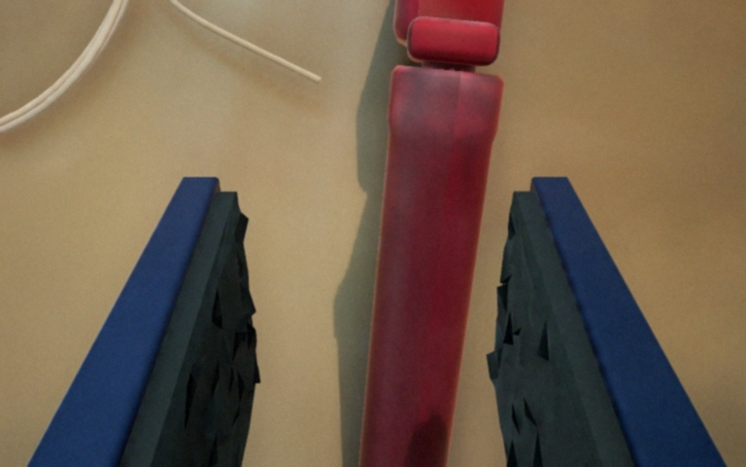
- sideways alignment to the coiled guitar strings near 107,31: Left by 50 mm.
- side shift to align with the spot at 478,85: Right by 13 mm.
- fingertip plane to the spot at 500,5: 47 mm.
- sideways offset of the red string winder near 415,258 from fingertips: Right by 5 mm.
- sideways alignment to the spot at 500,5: Right by 19 mm.
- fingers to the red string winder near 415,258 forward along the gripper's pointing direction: 15 mm.
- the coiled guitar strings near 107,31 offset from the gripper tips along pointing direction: 71 mm.
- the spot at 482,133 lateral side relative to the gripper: Right.
